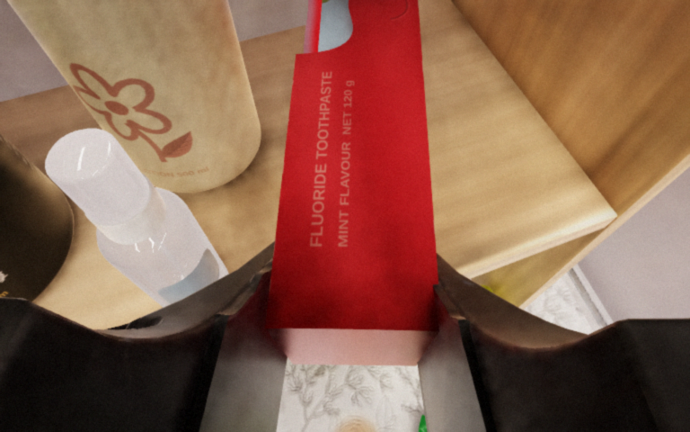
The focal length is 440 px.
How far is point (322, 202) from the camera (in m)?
0.113
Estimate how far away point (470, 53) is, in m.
0.286
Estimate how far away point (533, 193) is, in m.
0.234
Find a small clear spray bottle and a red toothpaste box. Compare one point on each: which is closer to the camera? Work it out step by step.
Small clear spray bottle: at (163, 254), depth ≈ 14.6 cm
Red toothpaste box: at (384, 309), depth ≈ 9.9 cm
Compare the depths: 9.9 < 14.6
Closer to the camera: red toothpaste box
